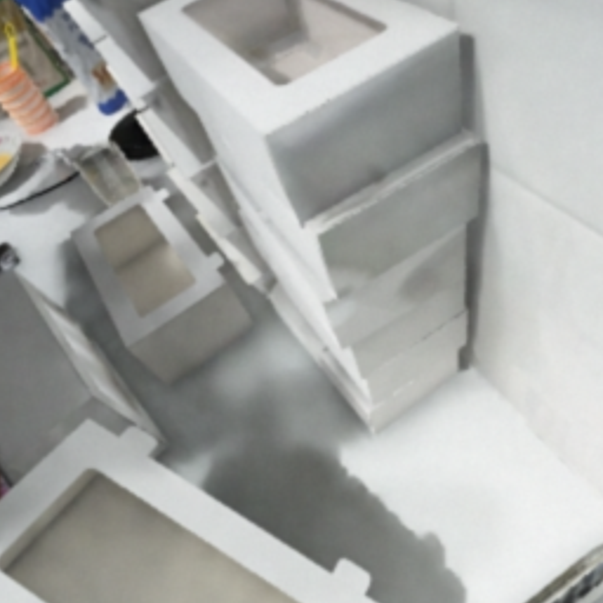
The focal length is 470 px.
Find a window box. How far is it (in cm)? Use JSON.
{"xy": [323, 128], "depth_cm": 21.4}
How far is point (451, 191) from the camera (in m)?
0.269
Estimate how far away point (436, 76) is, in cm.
22.7
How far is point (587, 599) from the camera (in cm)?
34.7
